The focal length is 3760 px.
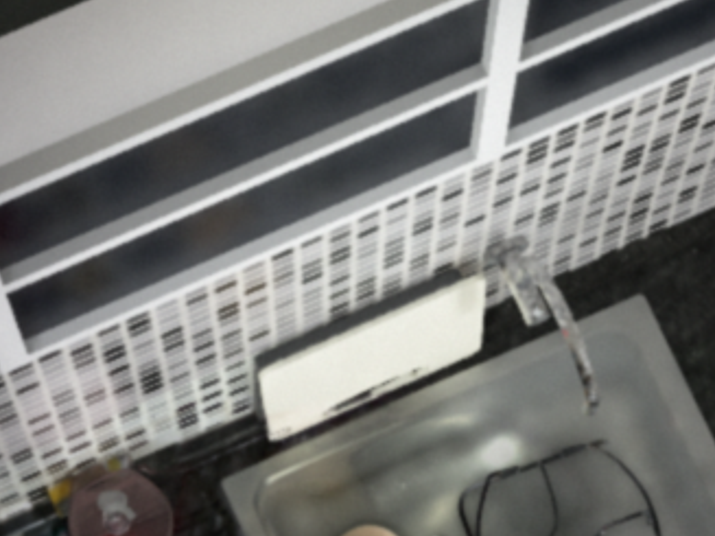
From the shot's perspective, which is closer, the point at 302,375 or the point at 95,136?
the point at 95,136

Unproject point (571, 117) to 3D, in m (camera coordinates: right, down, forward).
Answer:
(0.215, -0.151, 3.764)

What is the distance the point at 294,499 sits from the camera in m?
4.633

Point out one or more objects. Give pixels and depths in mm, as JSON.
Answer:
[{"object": "wall tap", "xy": [499, 257], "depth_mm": 4267}]

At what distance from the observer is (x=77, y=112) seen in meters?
3.105

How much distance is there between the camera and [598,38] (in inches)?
140.86

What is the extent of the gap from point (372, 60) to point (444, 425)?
1.395 meters

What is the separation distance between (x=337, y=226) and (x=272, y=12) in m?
0.706

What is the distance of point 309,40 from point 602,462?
5.274ft

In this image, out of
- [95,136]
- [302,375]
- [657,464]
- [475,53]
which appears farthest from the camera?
[657,464]

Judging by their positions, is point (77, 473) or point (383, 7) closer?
point (383, 7)

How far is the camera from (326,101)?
11.062ft

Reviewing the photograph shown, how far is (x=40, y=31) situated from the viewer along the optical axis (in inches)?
112.94

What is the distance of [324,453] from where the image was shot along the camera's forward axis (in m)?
4.547

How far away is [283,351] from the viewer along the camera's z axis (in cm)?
422.7

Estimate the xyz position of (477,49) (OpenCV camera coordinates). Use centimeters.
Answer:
(11.0, -19.9, 342.7)

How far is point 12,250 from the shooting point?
3.380 meters

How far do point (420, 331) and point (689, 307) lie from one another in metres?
0.407
